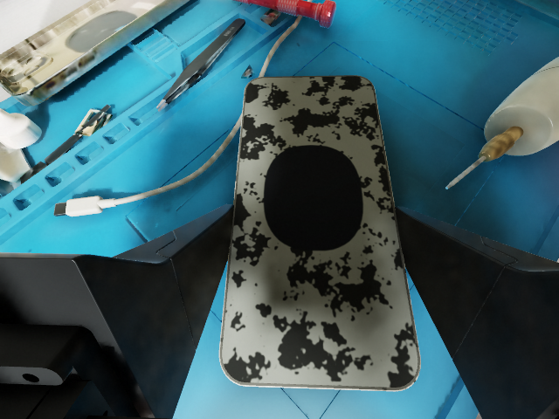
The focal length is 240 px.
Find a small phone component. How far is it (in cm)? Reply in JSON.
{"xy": [88, 130], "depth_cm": 14.5}
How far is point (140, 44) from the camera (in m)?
0.169
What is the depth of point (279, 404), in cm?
10.0
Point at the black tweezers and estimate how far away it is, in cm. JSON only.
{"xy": [213, 51], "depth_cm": 16.2}
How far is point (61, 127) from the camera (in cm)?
15.1
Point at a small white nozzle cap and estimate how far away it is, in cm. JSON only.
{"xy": [13, 133], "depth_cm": 13.5}
